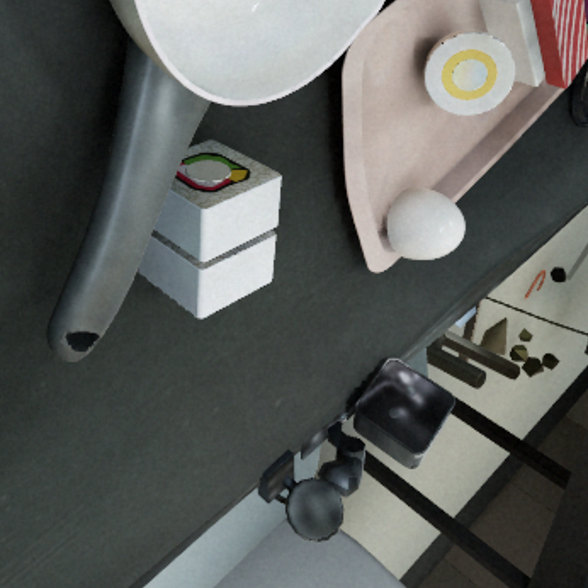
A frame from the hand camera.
**What's the camera's distance to the spot at pixel (24, 357) in cm?**
About 25.0 centimetres

**between the spot at pixel (153, 128) and the striped toy slab located at (554, 39) which is further from camera**
The striped toy slab located at (554, 39)

**Between the spot at pixel (225, 349) and the spot at pixel (247, 116), which is nearer the lens?**
The spot at pixel (247, 116)

**Which has the lower depth value, the spot at pixel (162, 546) or the spot at pixel (413, 454)?**
The spot at pixel (162, 546)

